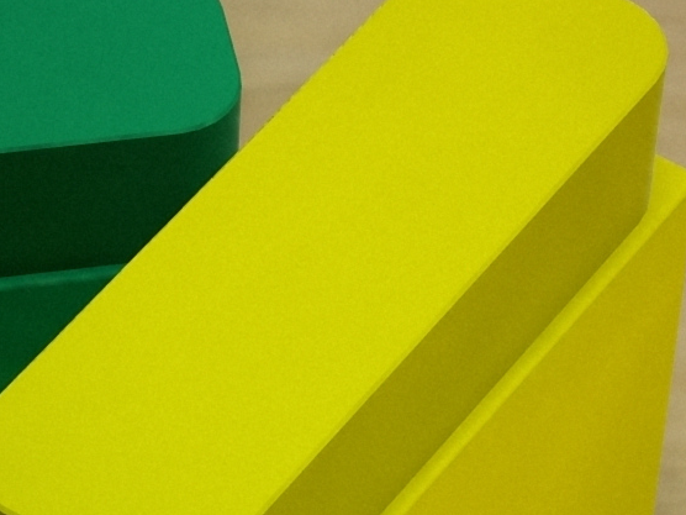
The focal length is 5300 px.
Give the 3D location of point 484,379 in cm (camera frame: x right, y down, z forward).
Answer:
(1.4, 1.2, 51.6)

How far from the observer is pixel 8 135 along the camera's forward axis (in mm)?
592

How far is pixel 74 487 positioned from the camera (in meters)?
0.48

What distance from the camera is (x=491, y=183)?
510mm

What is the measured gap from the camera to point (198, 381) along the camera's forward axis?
0.49 meters

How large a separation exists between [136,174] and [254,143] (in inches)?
3.40

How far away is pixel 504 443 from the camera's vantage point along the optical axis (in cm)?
52.4

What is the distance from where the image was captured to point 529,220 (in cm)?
50.8

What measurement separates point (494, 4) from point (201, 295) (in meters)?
0.05

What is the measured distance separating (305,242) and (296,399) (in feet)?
0.07

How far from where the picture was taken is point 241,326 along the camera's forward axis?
49.6 centimetres

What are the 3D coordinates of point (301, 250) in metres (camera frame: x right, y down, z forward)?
(-0.004, -0.001, 0.503)

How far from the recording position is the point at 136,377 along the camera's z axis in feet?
1.61

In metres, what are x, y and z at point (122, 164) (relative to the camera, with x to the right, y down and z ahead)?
(-0.025, -0.010, 0.596)

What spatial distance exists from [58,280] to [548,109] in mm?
104

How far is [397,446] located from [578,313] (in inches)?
1.29

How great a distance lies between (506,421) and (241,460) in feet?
0.15

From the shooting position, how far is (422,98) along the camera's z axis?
1.700ft
